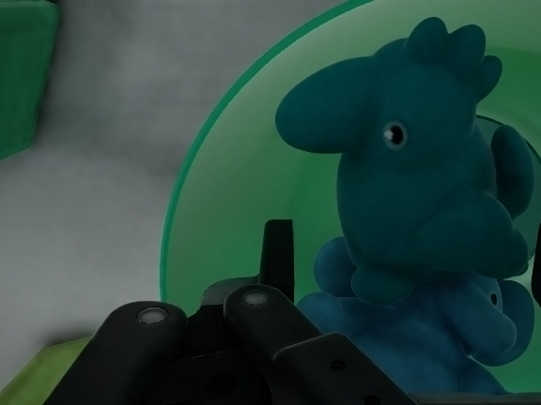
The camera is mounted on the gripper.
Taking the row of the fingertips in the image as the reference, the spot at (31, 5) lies above it.
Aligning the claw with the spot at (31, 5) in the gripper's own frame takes 0.113 meters to the left and 0.055 meters up.
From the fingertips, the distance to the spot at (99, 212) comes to 0.127 meters.
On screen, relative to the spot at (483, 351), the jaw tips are higher.
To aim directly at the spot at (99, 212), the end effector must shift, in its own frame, down.
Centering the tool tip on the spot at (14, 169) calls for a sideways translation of 0.135 meters to the left.
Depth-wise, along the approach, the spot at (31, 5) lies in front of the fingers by 0.060 meters.
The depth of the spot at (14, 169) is 0.243 meters.
